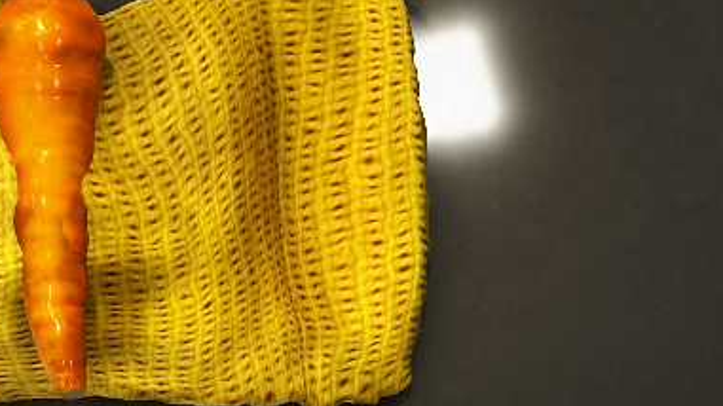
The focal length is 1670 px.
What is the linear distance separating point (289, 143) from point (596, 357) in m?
0.14

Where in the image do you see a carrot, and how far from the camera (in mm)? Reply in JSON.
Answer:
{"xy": [48, 57], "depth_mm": 536}

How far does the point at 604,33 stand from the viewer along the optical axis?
2.214 ft

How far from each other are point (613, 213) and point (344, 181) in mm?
113

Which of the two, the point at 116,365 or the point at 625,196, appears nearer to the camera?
the point at 116,365

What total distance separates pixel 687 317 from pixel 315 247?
0.15 m

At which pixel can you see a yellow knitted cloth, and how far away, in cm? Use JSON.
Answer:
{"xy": [276, 281], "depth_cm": 58.3}

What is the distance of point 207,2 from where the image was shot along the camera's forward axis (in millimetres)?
597

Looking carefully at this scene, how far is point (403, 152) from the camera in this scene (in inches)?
24.44

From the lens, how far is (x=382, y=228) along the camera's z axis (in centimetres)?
60.8

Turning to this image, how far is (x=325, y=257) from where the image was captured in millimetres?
600

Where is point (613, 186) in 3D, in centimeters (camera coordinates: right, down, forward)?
(9.9, -0.6, 65.5)

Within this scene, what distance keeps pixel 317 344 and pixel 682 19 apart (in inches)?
8.56

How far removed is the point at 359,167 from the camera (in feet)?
2.01

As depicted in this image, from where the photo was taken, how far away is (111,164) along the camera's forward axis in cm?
55.2

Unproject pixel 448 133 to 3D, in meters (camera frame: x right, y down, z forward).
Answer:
(0.034, -0.027, 0.649)

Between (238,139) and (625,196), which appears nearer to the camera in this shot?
(238,139)

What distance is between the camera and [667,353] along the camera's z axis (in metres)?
0.64
